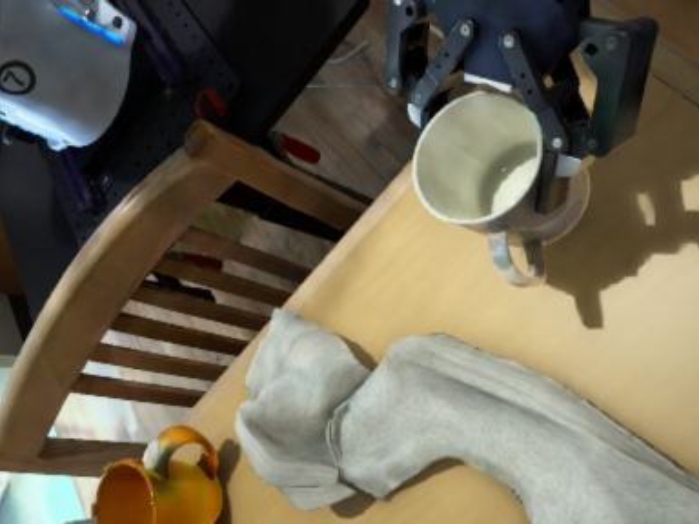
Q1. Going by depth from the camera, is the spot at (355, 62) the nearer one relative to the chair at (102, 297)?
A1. nope

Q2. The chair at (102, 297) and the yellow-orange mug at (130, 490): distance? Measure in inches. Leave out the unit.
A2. 7.7

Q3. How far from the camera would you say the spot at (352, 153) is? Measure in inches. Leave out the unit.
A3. 62.5

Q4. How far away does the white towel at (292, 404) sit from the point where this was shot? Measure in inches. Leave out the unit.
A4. 20.3

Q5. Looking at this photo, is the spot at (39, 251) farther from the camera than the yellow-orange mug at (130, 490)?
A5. yep

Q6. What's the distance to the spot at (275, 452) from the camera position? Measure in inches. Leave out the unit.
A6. 19.8

